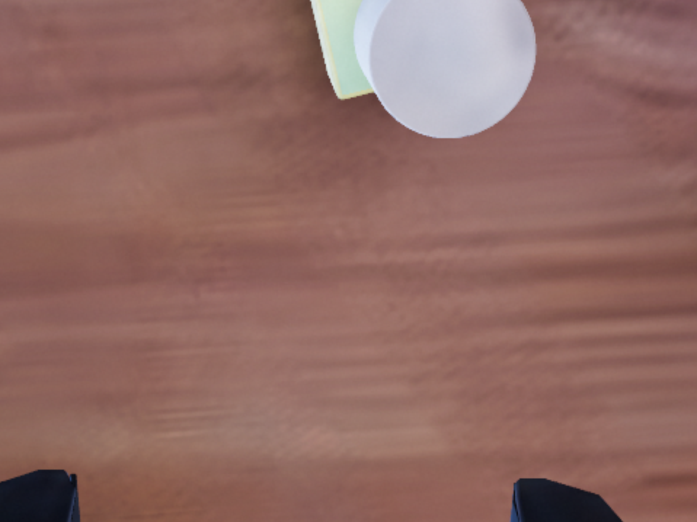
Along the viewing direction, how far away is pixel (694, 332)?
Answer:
~0.304 m
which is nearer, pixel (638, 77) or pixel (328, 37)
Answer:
pixel (328, 37)
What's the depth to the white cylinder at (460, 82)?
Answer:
~0.220 m
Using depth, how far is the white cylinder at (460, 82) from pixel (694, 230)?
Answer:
~0.100 m
